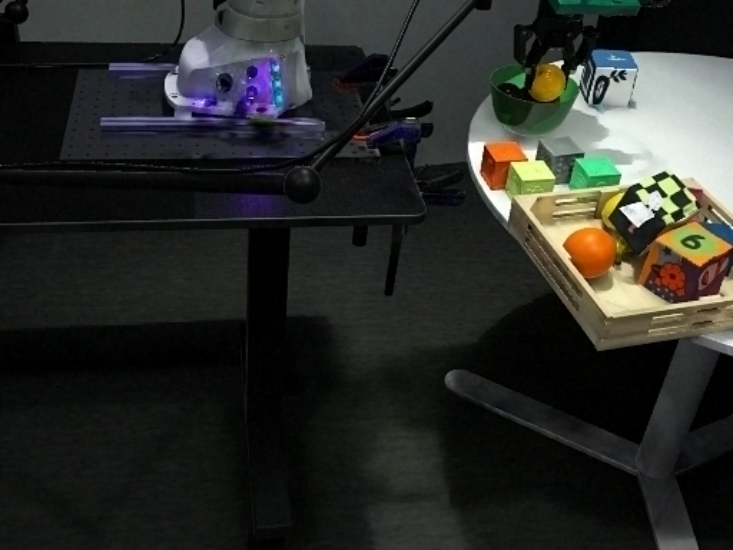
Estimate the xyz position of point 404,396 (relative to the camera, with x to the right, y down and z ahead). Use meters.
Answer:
(0.087, 0.278, 2.090)

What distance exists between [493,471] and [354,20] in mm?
1337

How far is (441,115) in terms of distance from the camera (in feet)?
9.334

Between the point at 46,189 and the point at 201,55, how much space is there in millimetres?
308

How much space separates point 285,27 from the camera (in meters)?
1.335

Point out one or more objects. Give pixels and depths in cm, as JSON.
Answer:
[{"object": "yellow fruit", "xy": [549, 85], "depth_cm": 147.6}, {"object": "orange number cube", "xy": [676, 254], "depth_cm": 116.5}, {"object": "toy block", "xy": [607, 86], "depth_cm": 166.0}, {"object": "checkered cube", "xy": [640, 221], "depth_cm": 119.4}]

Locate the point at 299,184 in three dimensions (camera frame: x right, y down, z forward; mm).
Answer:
(-54, -73, 736)

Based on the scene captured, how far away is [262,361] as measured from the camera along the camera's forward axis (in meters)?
1.739

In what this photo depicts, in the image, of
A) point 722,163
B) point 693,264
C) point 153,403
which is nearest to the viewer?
point 693,264

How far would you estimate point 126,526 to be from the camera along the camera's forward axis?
1751 millimetres

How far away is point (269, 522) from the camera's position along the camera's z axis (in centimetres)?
163.6

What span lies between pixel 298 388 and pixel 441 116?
1.142 m

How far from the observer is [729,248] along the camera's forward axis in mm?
1176

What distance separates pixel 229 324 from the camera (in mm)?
2253

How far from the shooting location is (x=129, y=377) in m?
2.080

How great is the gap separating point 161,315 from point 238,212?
1.114 m

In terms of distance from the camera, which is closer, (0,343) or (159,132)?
(159,132)

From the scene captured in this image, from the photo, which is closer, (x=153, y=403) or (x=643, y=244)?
(x=643, y=244)
